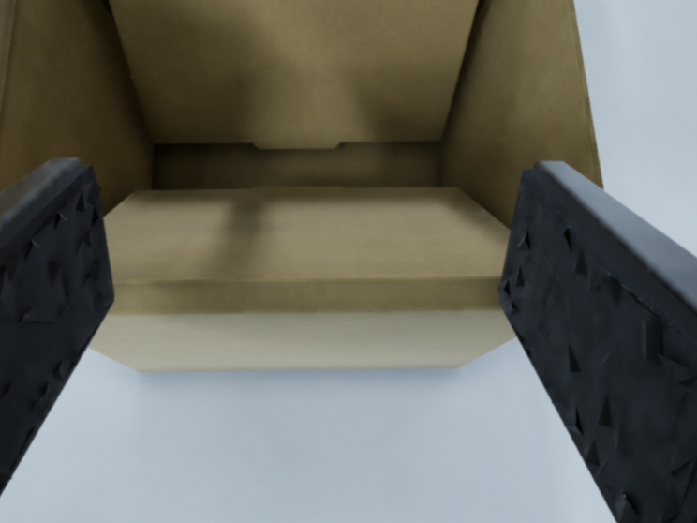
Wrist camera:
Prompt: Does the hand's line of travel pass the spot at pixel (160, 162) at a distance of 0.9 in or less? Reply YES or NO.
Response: NO

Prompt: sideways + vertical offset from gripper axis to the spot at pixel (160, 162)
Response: 2.0 in to the left and 0.9 in down

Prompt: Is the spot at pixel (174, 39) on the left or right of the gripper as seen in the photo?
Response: left

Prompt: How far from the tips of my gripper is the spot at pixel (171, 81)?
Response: 4.3 in

